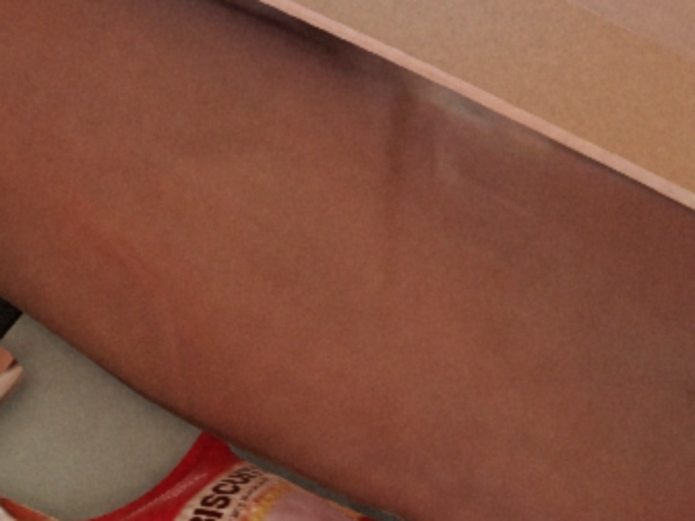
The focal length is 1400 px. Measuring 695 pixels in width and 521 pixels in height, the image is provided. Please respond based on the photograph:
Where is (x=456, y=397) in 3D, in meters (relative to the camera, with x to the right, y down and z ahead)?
(0.049, 0.063, 0.641)

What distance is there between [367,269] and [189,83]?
10.9 centimetres

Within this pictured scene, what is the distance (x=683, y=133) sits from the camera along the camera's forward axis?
0.601 m

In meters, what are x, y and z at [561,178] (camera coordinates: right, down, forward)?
(0.070, -0.027, 0.470)

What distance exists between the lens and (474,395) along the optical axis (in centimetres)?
62.8

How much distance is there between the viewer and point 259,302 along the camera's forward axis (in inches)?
27.37

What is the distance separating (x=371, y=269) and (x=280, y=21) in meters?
0.142

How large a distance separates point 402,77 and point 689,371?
5.91 inches

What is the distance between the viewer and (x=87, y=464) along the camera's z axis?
0.847m

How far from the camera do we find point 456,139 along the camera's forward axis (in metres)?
0.486

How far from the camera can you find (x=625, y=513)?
638mm

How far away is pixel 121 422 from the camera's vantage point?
86.0 centimetres

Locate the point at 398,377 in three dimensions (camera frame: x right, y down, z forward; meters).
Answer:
(0.024, 0.055, 0.662)

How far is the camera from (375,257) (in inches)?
23.01

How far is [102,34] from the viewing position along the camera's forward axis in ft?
1.863
